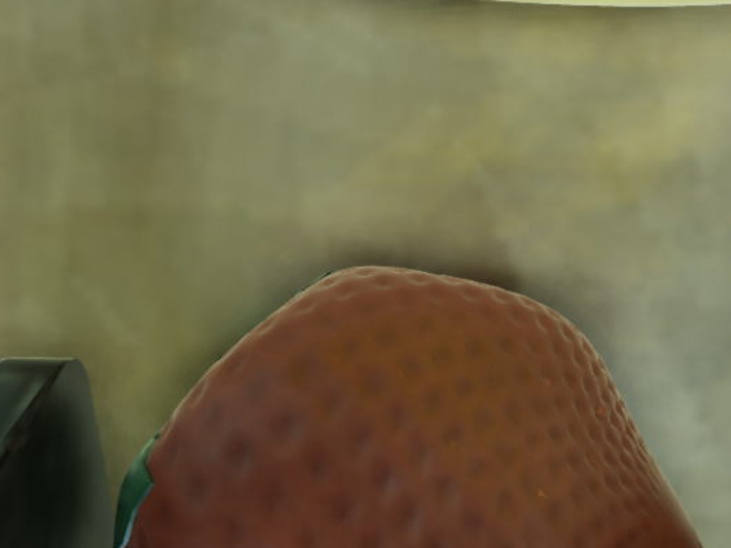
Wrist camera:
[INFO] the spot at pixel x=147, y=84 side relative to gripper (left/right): left
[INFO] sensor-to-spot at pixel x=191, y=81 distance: 7.9cm
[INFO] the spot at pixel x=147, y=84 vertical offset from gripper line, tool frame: up 2.9cm
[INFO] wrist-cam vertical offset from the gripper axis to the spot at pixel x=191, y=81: up 2.9cm
